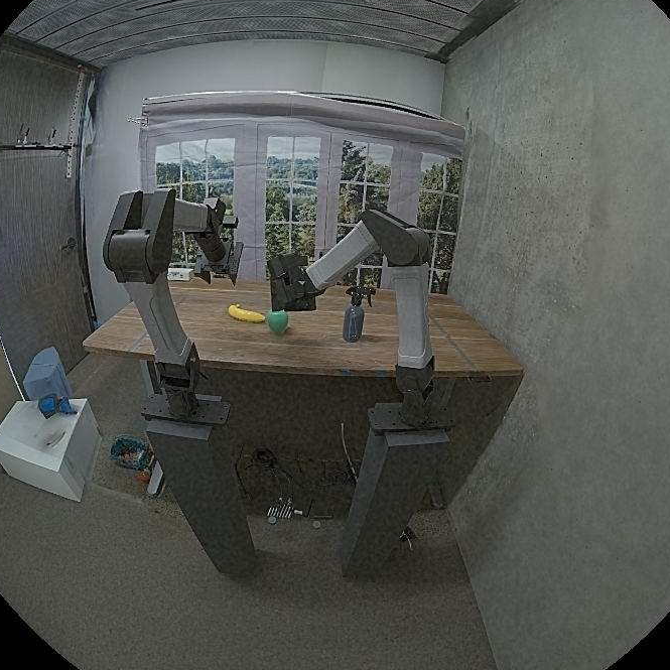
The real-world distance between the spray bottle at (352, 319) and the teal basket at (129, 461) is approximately 1.395 meters.
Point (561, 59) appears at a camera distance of 0.505 meters.
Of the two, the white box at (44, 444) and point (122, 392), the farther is point (122, 392).
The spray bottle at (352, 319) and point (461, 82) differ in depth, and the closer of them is the spray bottle at (352, 319).
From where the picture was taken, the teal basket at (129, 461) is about 1.263 meters away.
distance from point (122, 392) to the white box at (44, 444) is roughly 0.835 meters
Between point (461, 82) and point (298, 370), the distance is 1.830 meters.
